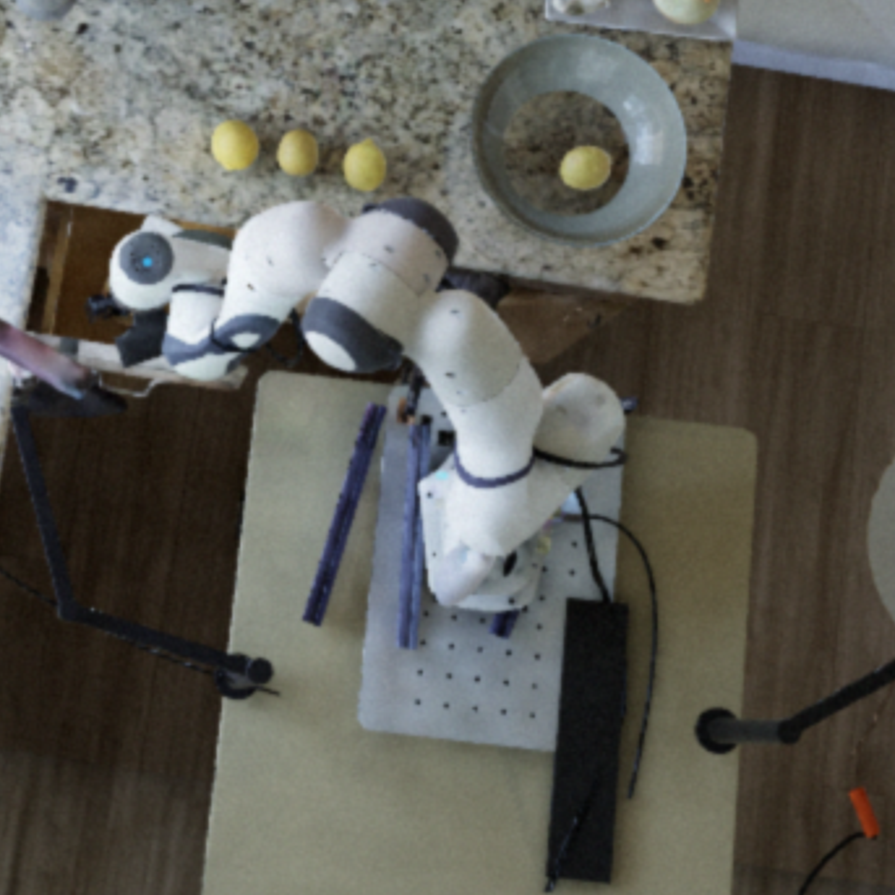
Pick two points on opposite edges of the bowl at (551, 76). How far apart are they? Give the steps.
Real size ≈ 29.0 cm
Opposite edges: (470, 140), (685, 140)
Size in pixels = 685 - 470 = 215 px
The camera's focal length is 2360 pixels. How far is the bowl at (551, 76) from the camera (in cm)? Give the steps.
Distance from the camera = focal length * real size / size in pixels = 2360 * 29.0 / 215 = 318.3 cm
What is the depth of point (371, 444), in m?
3.145
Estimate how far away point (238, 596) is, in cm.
312.3
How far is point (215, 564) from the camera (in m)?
3.976
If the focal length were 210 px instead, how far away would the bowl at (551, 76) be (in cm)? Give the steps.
Distance from the camera = focal length * real size / size in pixels = 210 * 29.0 / 215 = 28.3 cm
